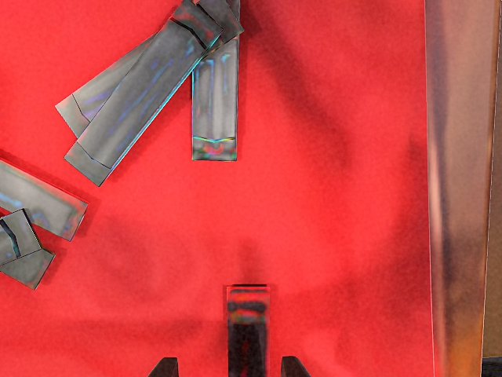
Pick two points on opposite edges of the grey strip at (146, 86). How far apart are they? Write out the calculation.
Actual size ≈ 4.3 cm
Opposite edges: (80, 171), (205, 12)
Size in pixels = sqrt((205 - 80)^2 + (171 - 12)^2) = 202 px
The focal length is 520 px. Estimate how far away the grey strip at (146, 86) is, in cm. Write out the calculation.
Depth = focal length * actual size / size in pixels = 520 * 4.3 / 202 = 11.1 cm
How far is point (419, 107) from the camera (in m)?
0.115
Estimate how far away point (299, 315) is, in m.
0.124
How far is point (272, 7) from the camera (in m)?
0.111
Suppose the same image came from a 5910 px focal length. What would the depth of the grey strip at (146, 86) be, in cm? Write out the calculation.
Depth = focal length * actual size / size in pixels = 5910 * 4.3 / 202 = 125.8 cm
